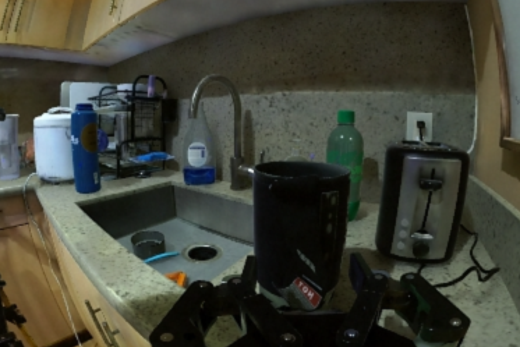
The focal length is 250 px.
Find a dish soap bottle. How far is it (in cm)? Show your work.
Pixel: (200, 148)
Endpoints: (182, 145), (214, 145)
Apparent size = 214 − 182 = 32 px
Actual size ≈ 11.1 cm
Distance = focal length × actual size / apparent size = 250 × 11.1 / 32 = 86.7 cm
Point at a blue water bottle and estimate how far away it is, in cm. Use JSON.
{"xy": [84, 124], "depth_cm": 56.1}
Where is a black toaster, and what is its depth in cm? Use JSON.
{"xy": [441, 191], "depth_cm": 30.5}
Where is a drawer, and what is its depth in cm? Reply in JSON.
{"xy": [21, 218], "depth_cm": 50.2}
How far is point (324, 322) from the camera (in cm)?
9.1
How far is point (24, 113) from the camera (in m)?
0.808
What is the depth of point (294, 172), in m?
0.309
